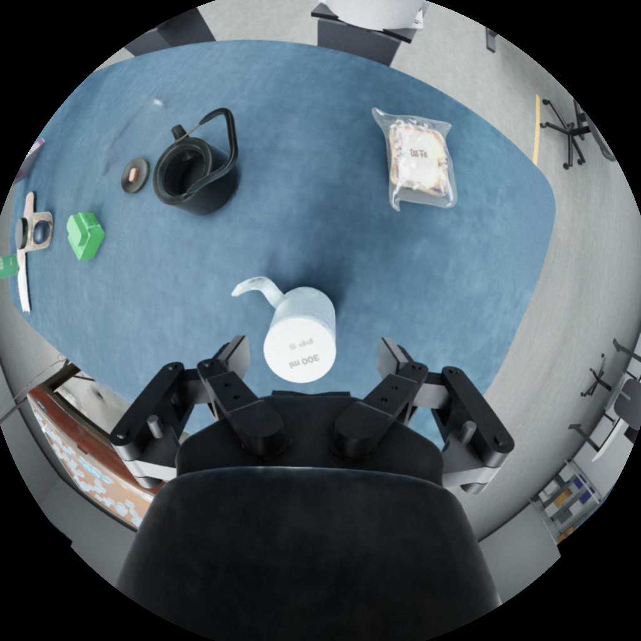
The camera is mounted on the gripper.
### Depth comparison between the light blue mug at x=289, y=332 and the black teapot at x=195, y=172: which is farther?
The black teapot.

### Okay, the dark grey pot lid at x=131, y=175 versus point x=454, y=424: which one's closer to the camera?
Point x=454, y=424.

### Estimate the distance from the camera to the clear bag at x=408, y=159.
214 mm.

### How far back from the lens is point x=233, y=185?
231 mm.

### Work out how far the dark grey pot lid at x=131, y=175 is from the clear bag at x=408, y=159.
379 mm.

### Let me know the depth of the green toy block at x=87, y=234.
209 mm.

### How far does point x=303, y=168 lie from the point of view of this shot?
238 mm.

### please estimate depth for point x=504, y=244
264 mm.

